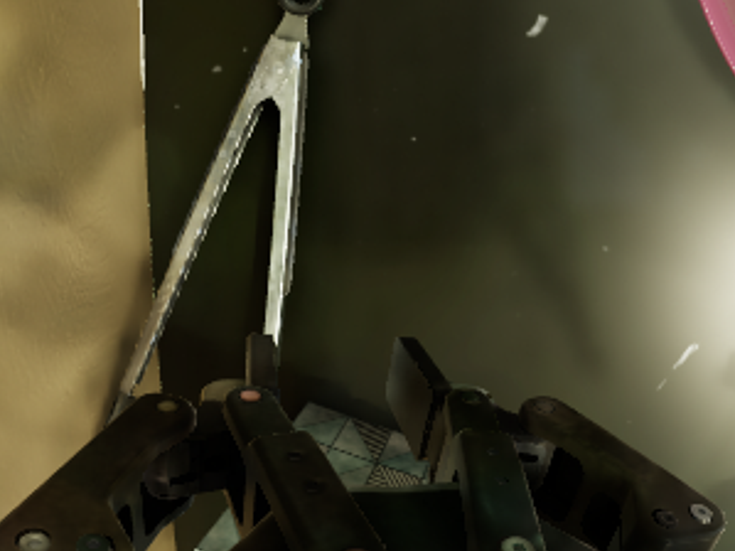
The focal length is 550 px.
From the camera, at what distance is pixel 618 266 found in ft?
0.832

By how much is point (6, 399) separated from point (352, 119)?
22.4 centimetres

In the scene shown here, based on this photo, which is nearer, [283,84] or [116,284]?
[283,84]

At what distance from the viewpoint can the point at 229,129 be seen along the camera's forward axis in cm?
25.3

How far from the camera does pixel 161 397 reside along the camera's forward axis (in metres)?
0.112

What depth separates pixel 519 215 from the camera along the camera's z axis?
25.9cm

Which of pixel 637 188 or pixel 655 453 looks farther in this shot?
pixel 655 453

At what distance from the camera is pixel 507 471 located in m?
0.097

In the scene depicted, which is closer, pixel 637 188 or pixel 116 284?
pixel 637 188

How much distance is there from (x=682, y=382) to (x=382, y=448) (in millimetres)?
171

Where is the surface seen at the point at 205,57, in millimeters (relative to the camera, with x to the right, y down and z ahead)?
(-82, -118, 271)

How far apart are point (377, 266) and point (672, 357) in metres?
0.165

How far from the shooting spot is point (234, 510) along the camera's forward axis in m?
0.112

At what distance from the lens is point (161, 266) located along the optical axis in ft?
1.073

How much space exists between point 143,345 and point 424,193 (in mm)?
170

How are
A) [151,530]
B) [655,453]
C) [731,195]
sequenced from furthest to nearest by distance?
[655,453]
[731,195]
[151,530]

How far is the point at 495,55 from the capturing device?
0.237 m

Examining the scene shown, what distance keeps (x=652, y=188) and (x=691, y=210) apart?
0.023 meters

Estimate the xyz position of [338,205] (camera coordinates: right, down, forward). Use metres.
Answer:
(-0.015, -0.036, 0.283)

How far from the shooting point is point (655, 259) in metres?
0.247

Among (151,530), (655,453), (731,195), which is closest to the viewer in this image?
(151,530)

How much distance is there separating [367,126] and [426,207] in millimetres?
48

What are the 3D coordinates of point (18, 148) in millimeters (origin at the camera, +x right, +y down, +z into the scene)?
(-156, -61, 211)
